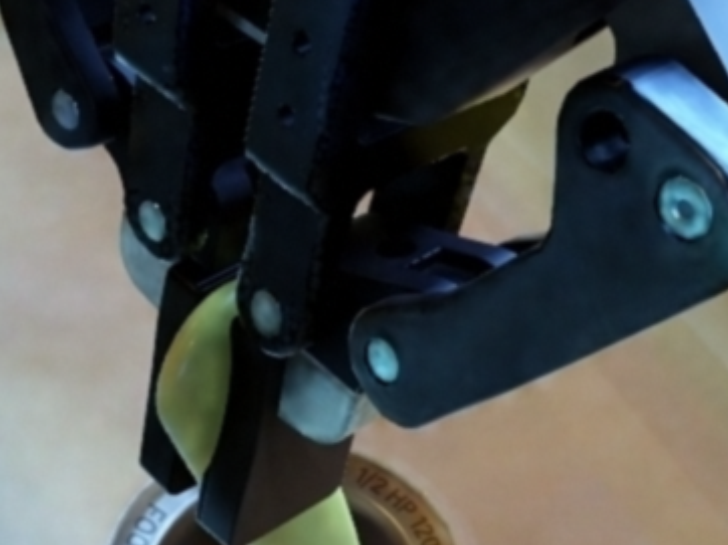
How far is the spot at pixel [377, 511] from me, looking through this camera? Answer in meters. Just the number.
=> 0.622
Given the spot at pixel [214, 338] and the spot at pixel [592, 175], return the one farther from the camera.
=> spot at pixel [214, 338]
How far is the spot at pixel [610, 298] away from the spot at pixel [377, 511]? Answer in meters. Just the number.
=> 0.452
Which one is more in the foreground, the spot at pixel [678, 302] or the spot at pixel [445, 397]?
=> spot at pixel [678, 302]
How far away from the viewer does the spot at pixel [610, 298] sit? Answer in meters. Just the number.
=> 0.177
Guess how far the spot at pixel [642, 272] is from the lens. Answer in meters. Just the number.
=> 0.173
